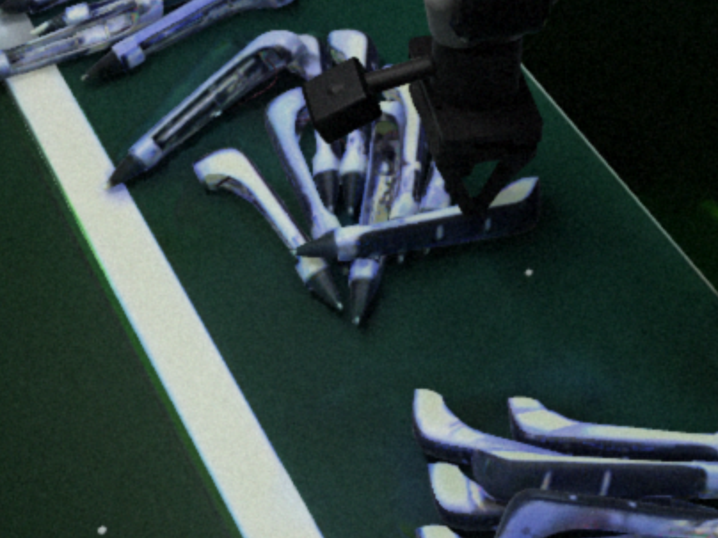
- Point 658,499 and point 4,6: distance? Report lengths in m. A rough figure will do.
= 0.7
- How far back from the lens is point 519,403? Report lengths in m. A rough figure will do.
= 1.1
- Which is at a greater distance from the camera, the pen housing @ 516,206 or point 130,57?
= point 130,57
